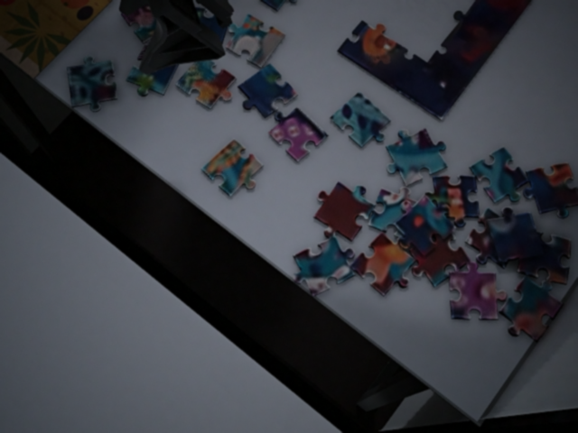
From the camera, how far is the surface at (357, 75)? No need to be exact. Spell it out.
=> thirty-one inches
Which has the larger distance to the camera, the surface at (276, 281) or the surface at (434, 97)?
=> the surface at (276, 281)
Straight-line distance, the surface at (158, 134) to the surface at (13, 2)? No need to be exact. Spell it out.
=> nine inches
Distance from the surface at (344, 112) to the surface at (434, 97)? No need to be exact. Spell it out.
=> four inches
How far into the scene is the surface at (158, 134), counting from the camera? No need to be exact. Spell it out.
=> thirty-one inches
Say the depth of the surface at (13, 2). No need to be exact. Spell it out.
=> thirty-two inches
Let me check the distance from the surface at (253, 151) to the surface at (357, 75). No need to be exact. Spell it out.
=> five inches
Work out how far the surface at (253, 151) is from the camera's viewpoint. No need to be exact. Spell it out.
=> thirty inches
